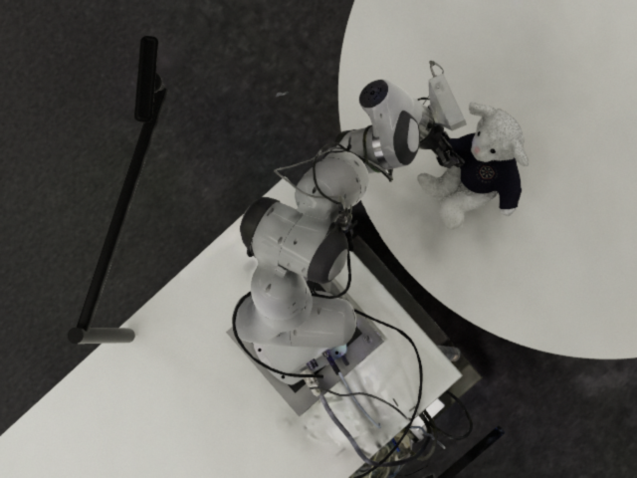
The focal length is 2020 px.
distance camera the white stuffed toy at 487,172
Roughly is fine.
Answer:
about 4.4 metres
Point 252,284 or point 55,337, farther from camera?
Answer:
point 55,337
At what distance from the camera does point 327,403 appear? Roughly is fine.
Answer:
about 4.5 metres
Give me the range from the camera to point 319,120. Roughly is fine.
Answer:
about 5.3 metres
